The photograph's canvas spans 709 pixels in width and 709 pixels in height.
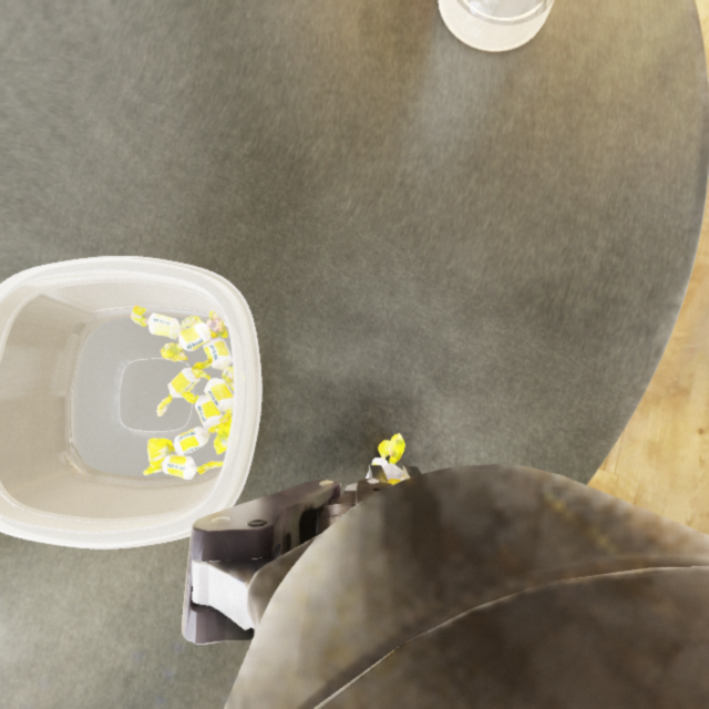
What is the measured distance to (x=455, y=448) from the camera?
26.4 cm

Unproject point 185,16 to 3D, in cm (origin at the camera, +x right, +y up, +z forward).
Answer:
(-14.4, 28.9, 29.4)

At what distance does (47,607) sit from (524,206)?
0.474 metres

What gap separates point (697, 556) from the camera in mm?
24

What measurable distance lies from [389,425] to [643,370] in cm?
20.7

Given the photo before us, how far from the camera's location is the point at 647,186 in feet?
0.945

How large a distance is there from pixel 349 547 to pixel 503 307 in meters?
0.272

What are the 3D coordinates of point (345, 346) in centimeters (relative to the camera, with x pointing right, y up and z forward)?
(-0.7, 0.7, 27.0)

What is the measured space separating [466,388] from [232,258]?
21.2cm

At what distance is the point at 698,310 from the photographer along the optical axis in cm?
105.4

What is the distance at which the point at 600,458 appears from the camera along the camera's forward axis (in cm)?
26.6

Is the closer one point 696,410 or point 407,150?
point 407,150

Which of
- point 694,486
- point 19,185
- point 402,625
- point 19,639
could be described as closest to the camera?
point 402,625

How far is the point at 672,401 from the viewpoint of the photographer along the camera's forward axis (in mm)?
1027

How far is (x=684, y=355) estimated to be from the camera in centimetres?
104.1

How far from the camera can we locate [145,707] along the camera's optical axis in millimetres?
242

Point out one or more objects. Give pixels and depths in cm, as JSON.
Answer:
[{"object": "yellow sweet", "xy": [221, 394], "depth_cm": 24.9}]

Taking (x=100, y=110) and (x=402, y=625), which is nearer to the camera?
(x=402, y=625)
